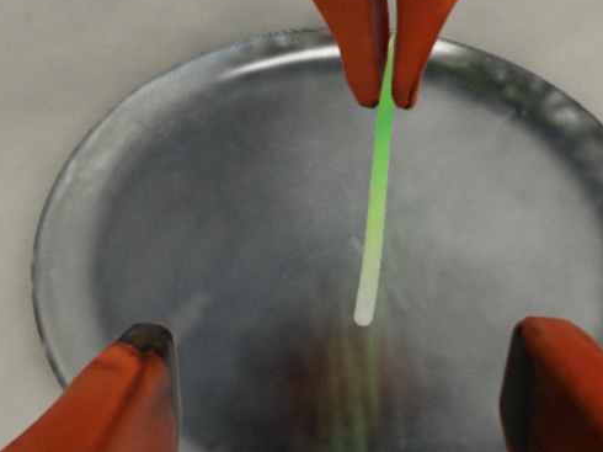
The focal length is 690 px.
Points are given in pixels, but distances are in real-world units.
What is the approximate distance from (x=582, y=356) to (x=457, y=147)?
9.52 inches

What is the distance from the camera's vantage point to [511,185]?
0.319 meters

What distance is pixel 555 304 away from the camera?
0.914ft

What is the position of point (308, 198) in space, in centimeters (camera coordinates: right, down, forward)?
(0.3, -1.2, 31.5)

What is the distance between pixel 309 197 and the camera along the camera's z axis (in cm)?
31.6

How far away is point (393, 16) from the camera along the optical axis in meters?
0.404

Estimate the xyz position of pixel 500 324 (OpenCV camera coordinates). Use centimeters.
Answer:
(7.9, 3.9, 27.3)

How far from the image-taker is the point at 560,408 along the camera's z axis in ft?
0.320

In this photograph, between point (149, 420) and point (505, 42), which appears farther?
point (505, 42)

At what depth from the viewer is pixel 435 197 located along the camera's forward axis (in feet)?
1.033

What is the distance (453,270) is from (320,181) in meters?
0.075

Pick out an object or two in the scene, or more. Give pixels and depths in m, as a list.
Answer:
- long thin green stalk (385, 96): 0.227 m

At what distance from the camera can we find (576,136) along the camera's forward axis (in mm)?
329

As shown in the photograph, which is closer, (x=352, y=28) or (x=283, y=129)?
(x=352, y=28)

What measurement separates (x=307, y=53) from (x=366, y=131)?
0.201ft

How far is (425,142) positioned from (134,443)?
0.266 metres

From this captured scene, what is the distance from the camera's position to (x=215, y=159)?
1.088 feet
